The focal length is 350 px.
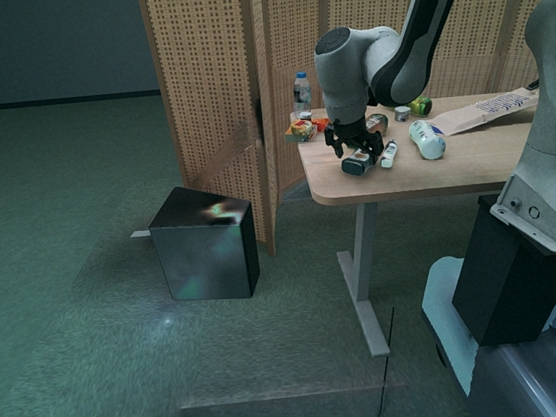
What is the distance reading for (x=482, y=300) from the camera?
80.8 cm

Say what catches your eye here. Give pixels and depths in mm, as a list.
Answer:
- food box [289,133]: 1123 mm
- round food container [305,125]: 1088 mm
- white bottle [423,137]: 958 mm
- long flat packet [452,119]: 1140 mm
- small slender white container [391,143]: 996 mm
- water bottle [300,98]: 1267 mm

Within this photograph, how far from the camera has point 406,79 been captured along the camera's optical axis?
59.7 centimetres

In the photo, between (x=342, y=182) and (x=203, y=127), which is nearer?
(x=342, y=182)

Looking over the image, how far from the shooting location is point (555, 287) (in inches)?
29.16

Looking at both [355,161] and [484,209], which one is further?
[355,161]

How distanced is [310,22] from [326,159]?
1273 millimetres

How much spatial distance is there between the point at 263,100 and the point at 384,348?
1128 mm

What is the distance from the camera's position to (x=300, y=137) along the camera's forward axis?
1.121 m

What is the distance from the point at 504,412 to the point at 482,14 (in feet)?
6.395

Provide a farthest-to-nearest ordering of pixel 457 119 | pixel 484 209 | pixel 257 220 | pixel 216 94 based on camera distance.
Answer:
pixel 257 220
pixel 216 94
pixel 457 119
pixel 484 209

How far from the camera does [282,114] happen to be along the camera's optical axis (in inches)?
77.52

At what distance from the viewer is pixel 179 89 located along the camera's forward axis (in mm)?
1497

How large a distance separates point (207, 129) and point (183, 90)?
18.7 centimetres

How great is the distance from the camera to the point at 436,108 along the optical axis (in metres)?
1.322

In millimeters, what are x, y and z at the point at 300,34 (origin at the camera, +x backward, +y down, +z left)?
(-1876, -945, -120)

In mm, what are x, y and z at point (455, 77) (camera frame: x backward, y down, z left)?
(-2056, -782, -1053)

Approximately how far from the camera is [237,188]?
1.660 metres
